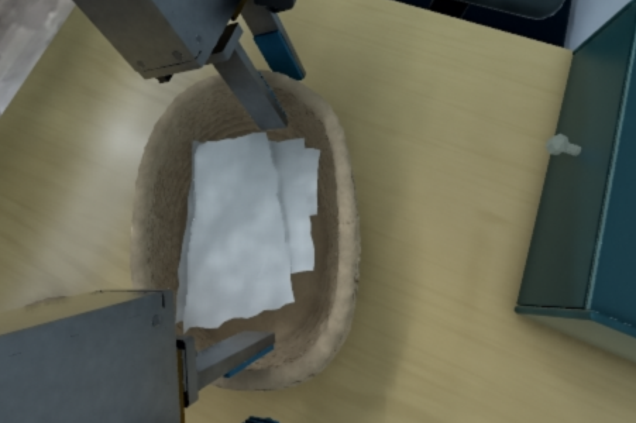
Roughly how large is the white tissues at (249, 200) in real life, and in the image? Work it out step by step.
Actual size ≈ 12.7 cm
Edges: (243, 316), (253, 132)
Size in the image = √((253 - 243)² + (316 - 132)²) = 184 px
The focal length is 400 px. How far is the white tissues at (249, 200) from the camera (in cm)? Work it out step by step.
Distance = focal length · actual size / size in the image = 400 · 12.7 / 184 = 27.6 cm
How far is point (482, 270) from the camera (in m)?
0.313
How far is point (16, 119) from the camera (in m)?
0.391
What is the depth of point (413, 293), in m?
0.311
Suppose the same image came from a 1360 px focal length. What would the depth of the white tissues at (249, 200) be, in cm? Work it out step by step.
Distance = focal length · actual size / size in the image = 1360 · 12.7 / 184 = 93.9 cm
